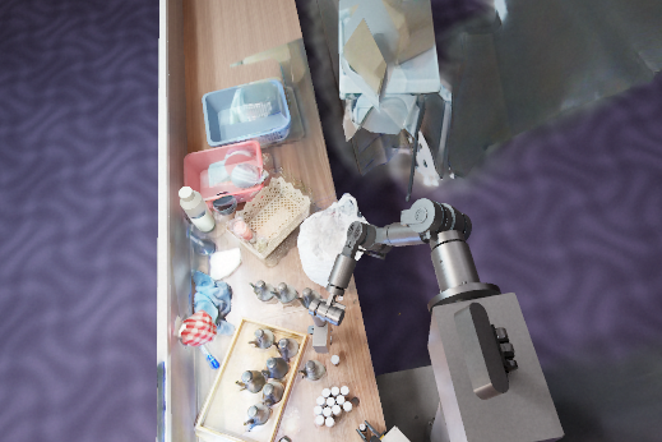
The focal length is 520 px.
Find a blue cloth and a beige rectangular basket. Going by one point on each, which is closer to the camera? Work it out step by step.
Blue cloth: at (214, 295), depth ≈ 186.4 cm
Beige rectangular basket: at (285, 201), depth ≈ 211.5 cm
Compare the depths: 186.4 < 211.5
Closer: blue cloth
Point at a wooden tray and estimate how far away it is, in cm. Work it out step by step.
Location: (218, 418)
Edges: (219, 370), (289, 394)
Size in the image = sqrt((289 - 219)^2 + (394 - 370)^2) = 74 px
Real size ≈ 25.4 cm
Depth = focal length * real size / size in the image = 520 * 25.4 / 74 = 178.5 cm
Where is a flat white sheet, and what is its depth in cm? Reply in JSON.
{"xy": [218, 259], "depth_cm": 199.5}
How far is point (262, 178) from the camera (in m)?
2.048
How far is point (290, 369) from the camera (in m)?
1.754
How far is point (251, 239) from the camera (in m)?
2.037
